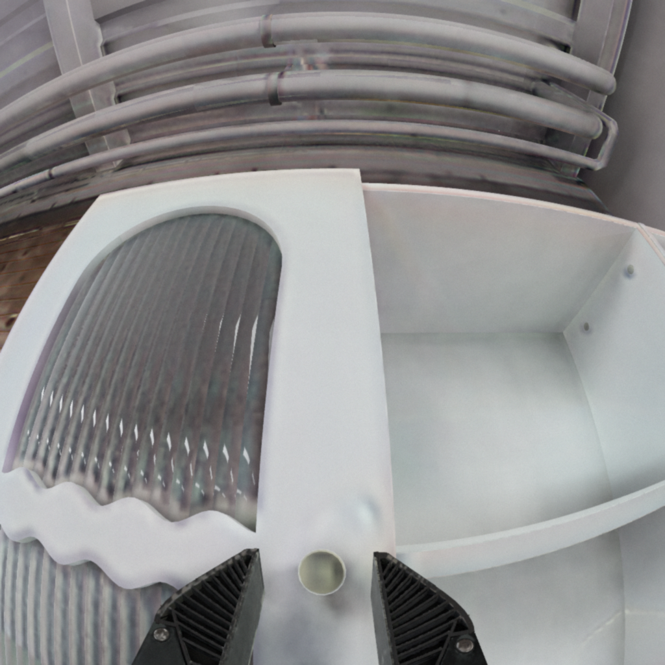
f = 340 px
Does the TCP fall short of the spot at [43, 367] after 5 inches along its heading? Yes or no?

no

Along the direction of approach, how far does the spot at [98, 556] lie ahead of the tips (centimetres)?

0.7

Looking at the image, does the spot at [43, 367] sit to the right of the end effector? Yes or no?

no

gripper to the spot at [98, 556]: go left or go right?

left

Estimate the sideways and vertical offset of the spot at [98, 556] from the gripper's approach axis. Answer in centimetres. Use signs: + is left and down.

[+11.2, +2.3]

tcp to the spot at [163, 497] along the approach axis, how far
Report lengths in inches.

1.6

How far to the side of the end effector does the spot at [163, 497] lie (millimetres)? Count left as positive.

+81

